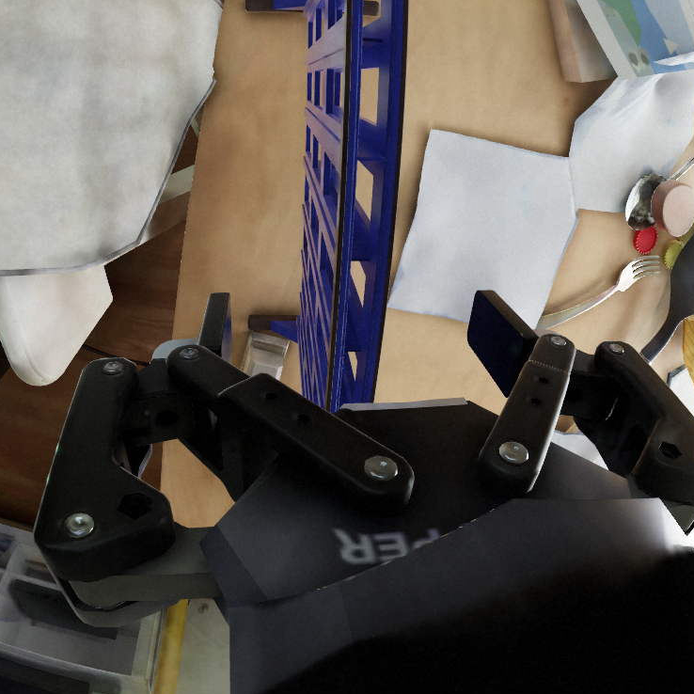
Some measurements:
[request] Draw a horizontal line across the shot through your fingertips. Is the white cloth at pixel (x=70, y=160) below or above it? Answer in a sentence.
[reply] In the shot, the white cloth at pixel (x=70, y=160) is above the fingertips.
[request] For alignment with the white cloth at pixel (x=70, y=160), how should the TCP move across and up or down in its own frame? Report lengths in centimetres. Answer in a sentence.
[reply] For a straight-on approach to the white cloth, shift the end effector 13.3 cm left and 4.2 cm up.
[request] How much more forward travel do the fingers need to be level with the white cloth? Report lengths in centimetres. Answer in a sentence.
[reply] Moving straight along its axis, the tool tip reaches the level of the white cloth after 8.5 cm.
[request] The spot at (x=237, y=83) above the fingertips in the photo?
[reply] Yes.
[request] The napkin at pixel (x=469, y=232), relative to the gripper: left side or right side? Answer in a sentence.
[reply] The lateral correction needed for the napkin at pixel (x=469, y=232) is to the right.
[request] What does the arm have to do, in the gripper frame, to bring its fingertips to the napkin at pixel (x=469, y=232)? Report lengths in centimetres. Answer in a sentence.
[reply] Measured from the fingertips in the gripper frame, the napkin at pixel (x=469, y=232) lies 14.5 cm right, 4.1 cm down and 21.3 cm forward.
